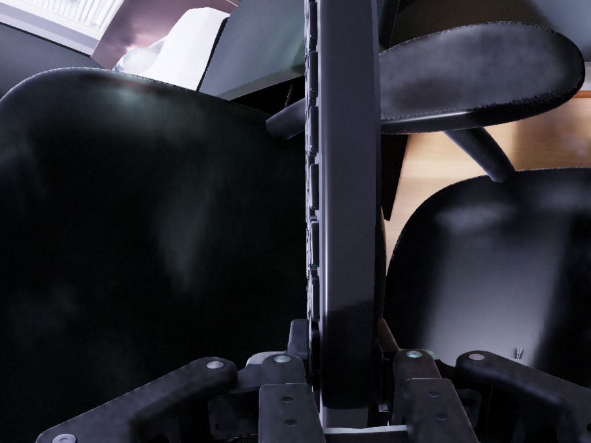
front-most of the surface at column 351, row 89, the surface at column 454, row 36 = The surface at column 351, row 89
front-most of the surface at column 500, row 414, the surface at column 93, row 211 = The surface at column 500, row 414
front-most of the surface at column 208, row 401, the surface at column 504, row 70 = The surface at column 208, row 401
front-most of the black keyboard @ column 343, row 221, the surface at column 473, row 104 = The black keyboard @ column 343, row 221
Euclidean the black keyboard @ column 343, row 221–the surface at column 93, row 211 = 32.1 cm
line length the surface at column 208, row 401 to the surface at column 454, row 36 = 35.8 cm
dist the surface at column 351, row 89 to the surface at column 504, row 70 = 25.3 cm
